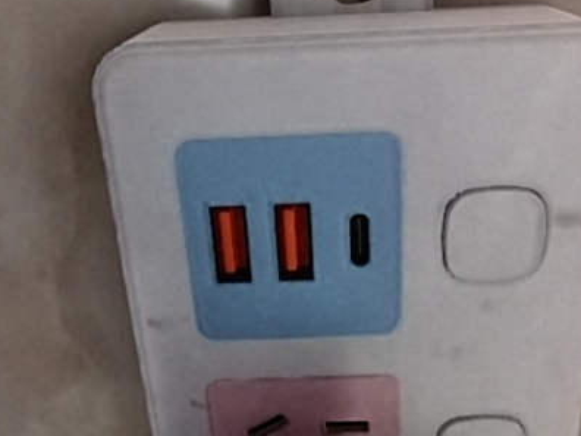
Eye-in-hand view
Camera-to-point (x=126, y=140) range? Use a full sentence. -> The camera sees point (x=126, y=140) at a depth of 11.0 cm.
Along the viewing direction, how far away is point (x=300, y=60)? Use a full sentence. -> The distance between the lens and point (x=300, y=60) is 10.5 cm.
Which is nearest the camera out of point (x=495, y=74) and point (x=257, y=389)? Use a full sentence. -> Checking point (x=495, y=74) against point (x=257, y=389), the one with less depth is point (x=495, y=74).
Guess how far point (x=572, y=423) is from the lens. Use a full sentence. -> Along the camera's viewing axis, point (x=572, y=423) is 12.4 cm out.
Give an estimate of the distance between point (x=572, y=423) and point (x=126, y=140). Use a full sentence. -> The 3D distance between point (x=572, y=423) and point (x=126, y=140) comes to 8.9 cm.
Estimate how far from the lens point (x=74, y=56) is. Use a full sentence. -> Seen from the camera, point (x=74, y=56) lies at a depth of 13.7 cm.
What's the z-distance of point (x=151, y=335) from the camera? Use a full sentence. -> From the viewpoint of this photo, point (x=151, y=335) is 12.2 cm away.
